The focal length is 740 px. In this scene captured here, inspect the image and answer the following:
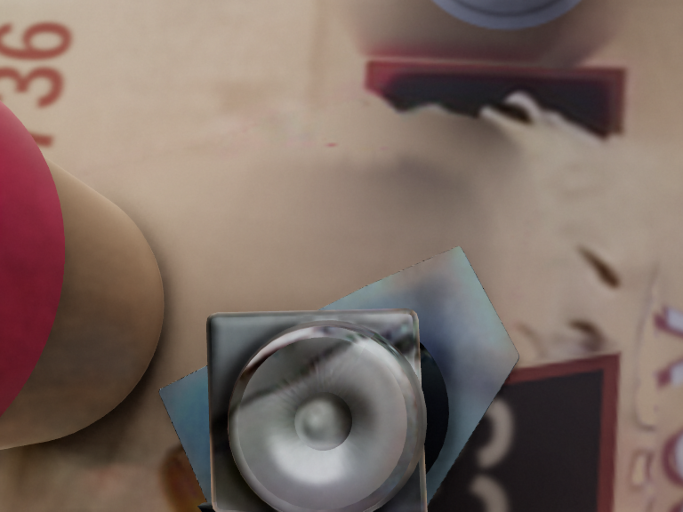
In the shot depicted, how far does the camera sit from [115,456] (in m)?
0.19

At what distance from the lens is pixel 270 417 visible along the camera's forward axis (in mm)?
130

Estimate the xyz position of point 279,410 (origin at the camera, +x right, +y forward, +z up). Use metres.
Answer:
(-0.011, 0.131, -0.027)

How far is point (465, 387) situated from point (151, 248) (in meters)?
0.09

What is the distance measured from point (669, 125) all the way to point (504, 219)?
0.05m

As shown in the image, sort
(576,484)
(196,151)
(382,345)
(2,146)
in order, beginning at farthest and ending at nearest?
1. (196,151)
2. (576,484)
3. (382,345)
4. (2,146)

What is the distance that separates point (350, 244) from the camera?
198 millimetres

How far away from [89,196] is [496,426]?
0.372 ft

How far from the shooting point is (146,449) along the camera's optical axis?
0.628 feet

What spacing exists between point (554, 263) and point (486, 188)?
27mm

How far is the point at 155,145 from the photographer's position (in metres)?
0.21

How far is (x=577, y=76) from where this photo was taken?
0.20m

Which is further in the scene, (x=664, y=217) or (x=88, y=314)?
(x=664, y=217)

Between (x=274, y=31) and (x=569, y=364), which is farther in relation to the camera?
(x=274, y=31)

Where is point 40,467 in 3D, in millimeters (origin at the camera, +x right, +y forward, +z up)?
(-78, 192, -55)

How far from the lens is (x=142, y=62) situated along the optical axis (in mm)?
211

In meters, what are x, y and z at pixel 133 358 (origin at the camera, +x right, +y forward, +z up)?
(-0.050, 0.177, -0.025)

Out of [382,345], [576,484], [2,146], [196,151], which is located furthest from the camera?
[196,151]

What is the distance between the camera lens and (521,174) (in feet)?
0.65

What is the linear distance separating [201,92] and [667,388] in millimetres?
148

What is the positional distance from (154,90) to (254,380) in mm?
111

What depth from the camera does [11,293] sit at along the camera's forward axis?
10.4cm

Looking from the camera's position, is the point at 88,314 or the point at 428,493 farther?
the point at 428,493
